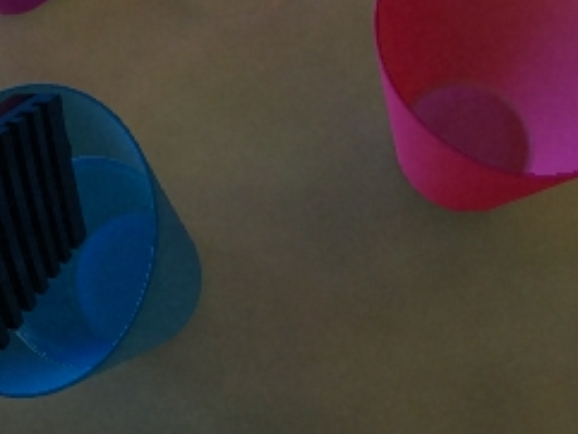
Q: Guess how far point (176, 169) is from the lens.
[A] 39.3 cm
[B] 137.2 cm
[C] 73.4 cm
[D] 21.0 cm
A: [D] 21.0 cm
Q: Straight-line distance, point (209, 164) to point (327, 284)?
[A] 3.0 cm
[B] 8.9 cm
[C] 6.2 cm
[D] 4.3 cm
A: [C] 6.2 cm
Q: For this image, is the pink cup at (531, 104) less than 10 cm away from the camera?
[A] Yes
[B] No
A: [B] No
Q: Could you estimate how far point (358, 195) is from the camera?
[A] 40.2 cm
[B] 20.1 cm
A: [B] 20.1 cm
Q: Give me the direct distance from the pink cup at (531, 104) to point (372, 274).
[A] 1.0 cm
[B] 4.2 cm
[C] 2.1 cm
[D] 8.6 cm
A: [D] 8.6 cm
